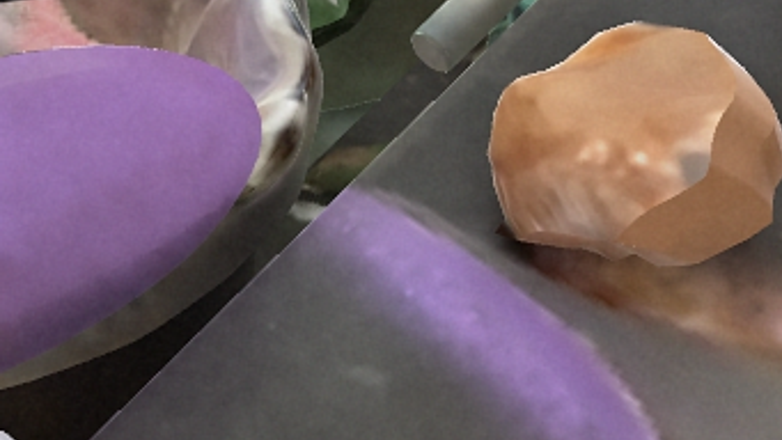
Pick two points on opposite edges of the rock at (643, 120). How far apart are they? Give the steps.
True size ≈ 6.3 cm
Edges: (623, 258), (658, 25)
Size in pixels = √((658 - 623)² + (258 - 25)²) = 236 px
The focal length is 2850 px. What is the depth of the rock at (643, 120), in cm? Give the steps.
Distance = focal length · true size / size in pixels = 2850 · 6.3 / 236 = 76.1 cm
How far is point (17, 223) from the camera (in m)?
0.714
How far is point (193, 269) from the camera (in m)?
0.870
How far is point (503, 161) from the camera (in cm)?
74.5
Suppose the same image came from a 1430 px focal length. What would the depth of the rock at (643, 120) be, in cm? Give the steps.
Distance = focal length · true size / size in pixels = 1430 · 6.3 / 236 = 38.2 cm
